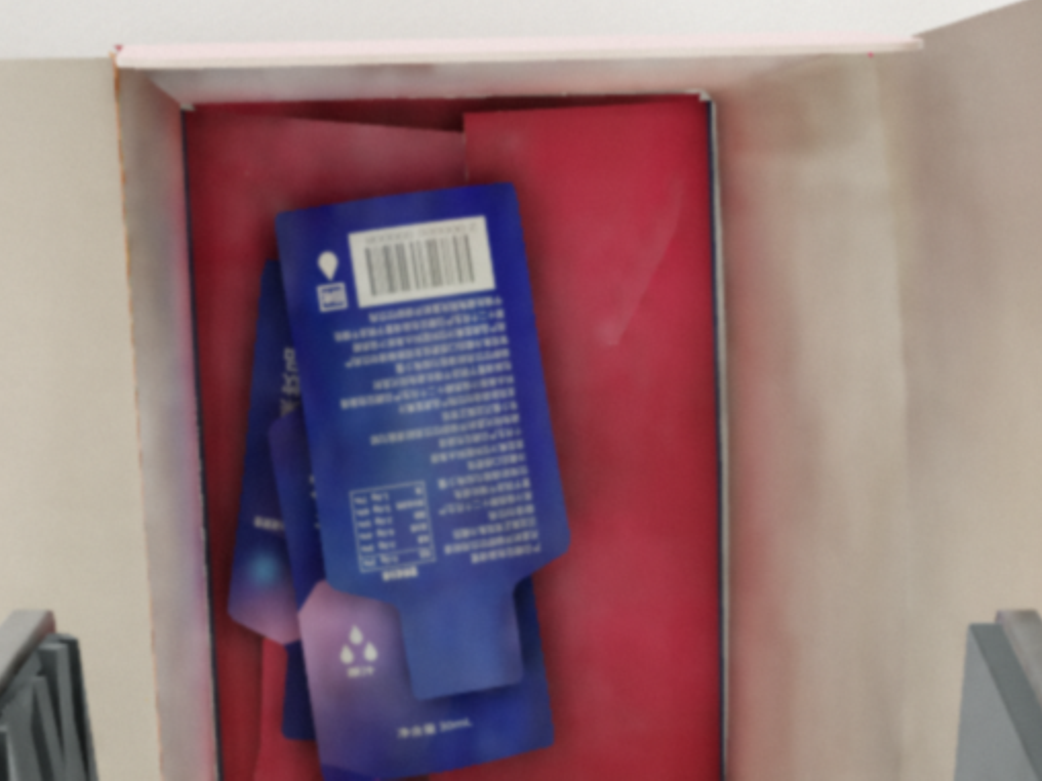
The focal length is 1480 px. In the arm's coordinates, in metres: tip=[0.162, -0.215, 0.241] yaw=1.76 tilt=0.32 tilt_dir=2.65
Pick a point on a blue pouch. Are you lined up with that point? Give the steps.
Blue pouch: pixel (431, 515)
Going straight down, the gripper lands at: (387, 404)
Error right in the picture ≈ 0.012 m
Error up in the picture ≈ -0.030 m
Picture right, in the arm's axes = (cos(yaw), sin(yaw)) = (cos(1.76), sin(1.76)) = (-0.188, 0.982)
Picture up, in the arm's axes = (-sin(yaw), cos(yaw)) = (-0.982, -0.188)
Move = error right × picture right + error up × picture up = 0.012 × (-0.188, 0.982) + (-0.030) × (-0.982, -0.188) = (0.027, 0.017) m
New position = tip + move = (0.162, -0.215) + (0.027, 0.017) = (0.189, -0.198) m
Distance to move = √(0.027² + 0.017²) = 0.032 m
Lined up (within 0.02 m)? 0.032 ≥ 0.02, so no
